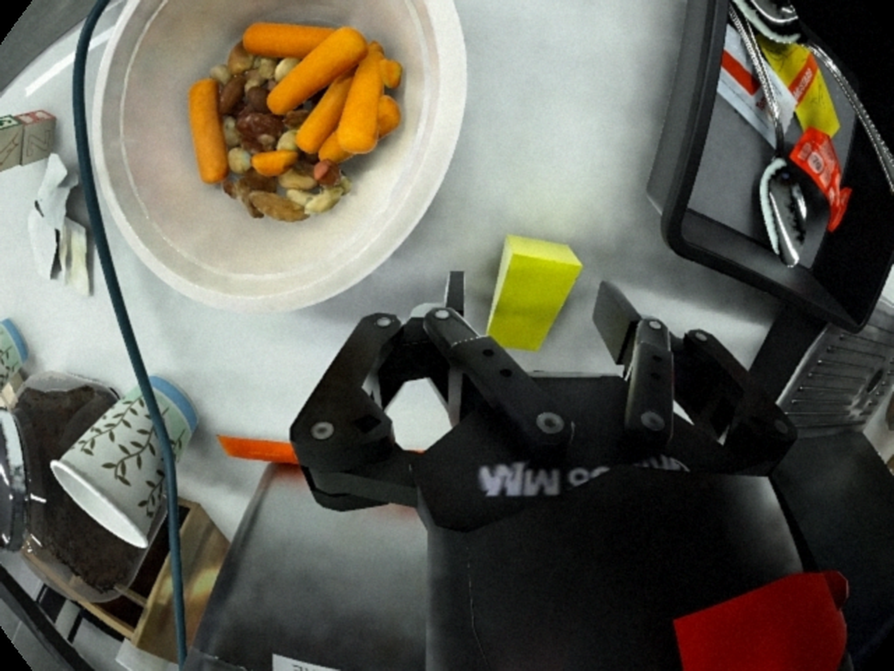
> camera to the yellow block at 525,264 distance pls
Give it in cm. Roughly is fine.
about 14 cm
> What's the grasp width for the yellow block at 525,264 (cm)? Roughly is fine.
about 3 cm
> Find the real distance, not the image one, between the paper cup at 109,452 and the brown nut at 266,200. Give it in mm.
about 189 mm
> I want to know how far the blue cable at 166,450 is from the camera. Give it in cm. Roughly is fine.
about 19 cm
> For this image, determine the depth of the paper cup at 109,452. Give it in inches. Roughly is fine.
about 6 in
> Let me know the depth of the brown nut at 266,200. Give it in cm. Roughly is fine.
about 14 cm
